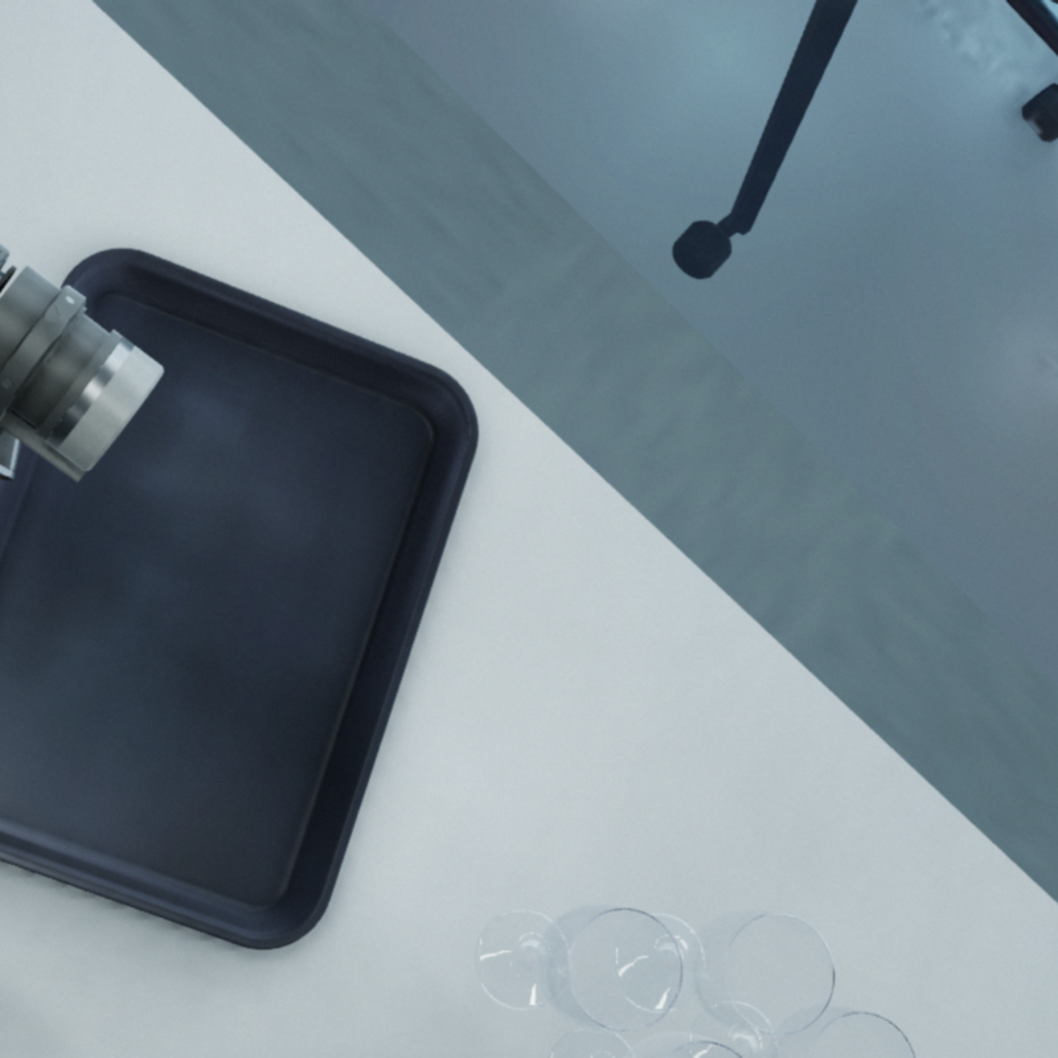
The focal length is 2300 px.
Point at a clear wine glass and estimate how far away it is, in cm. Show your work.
Location: (623, 971)
Edge pixels: (578, 906), (578, 1027)
Size in the image = 1027 - 906 = 121 px
Physical size: about 7.1 cm
Distance from the camera = focal length * physical size / size in the image = 2300 * 7.1 / 121 = 135.0 cm
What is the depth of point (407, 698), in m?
1.549
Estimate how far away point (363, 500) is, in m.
1.560
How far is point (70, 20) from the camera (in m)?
1.572
